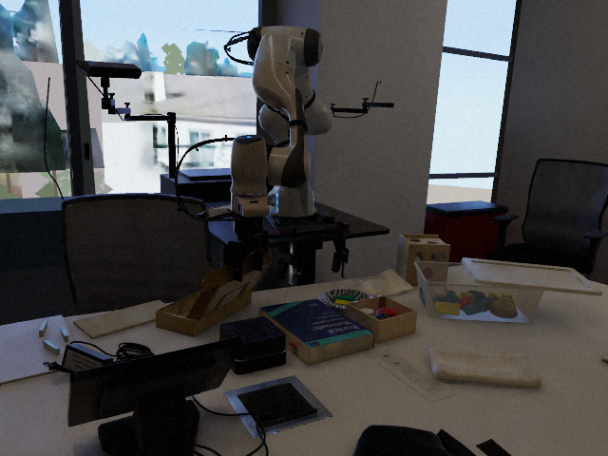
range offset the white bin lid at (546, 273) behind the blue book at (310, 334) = 301 mm.
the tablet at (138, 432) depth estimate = 800 mm.
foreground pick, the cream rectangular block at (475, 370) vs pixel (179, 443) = Pixel (179, 443).
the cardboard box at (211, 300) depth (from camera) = 1205 mm.
